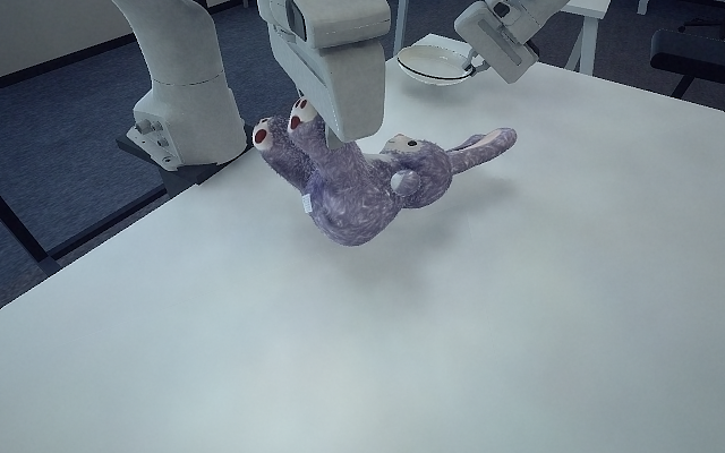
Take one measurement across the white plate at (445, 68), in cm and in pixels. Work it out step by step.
Actual size ≈ 17.7 cm
Edge pixels: (396, 59), (473, 72)
Size in pixels = √((473 − 396)² + (72 − 59)²) = 78 px
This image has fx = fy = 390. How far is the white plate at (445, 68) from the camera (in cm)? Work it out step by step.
Distance = focal length × actual size ÷ size in pixels = 390 × 17.7 ÷ 78 = 88.5 cm
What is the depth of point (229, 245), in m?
0.569
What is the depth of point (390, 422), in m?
0.408
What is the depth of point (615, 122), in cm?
88.2
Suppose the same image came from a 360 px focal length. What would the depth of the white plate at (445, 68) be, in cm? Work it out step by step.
Distance = focal length × actual size ÷ size in pixels = 360 × 17.7 ÷ 78 = 81.7 cm
